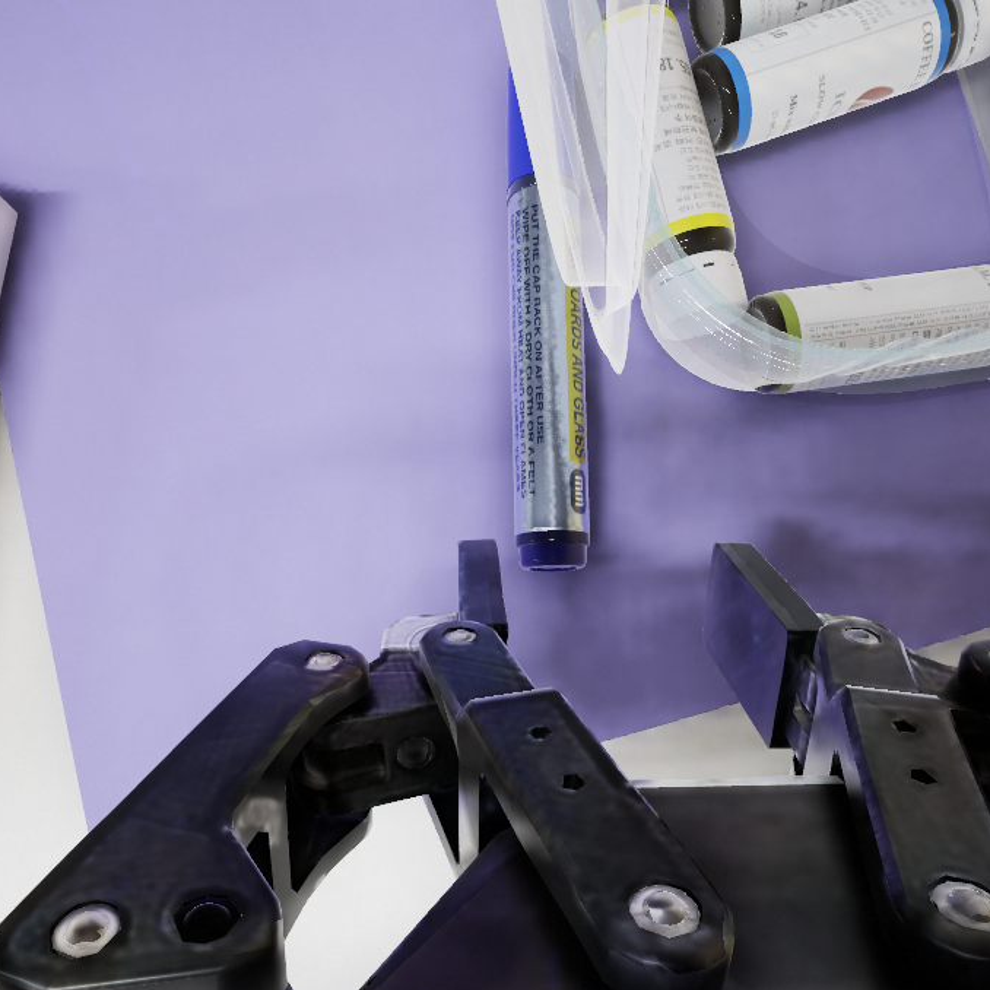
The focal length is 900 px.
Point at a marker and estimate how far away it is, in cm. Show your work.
Position in the image: (549, 402)
Endpoints: (511, 373), (585, 372)
Size in the image = √((585 - 511)² + (373 - 372)²) = 74 px
Actual size ≈ 1.7 cm
Distance = focal length · actual size / size in the image = 900 · 1.7 / 74 = 20.7 cm
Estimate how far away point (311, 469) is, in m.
0.22
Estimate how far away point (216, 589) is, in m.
0.21
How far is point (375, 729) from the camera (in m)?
0.12
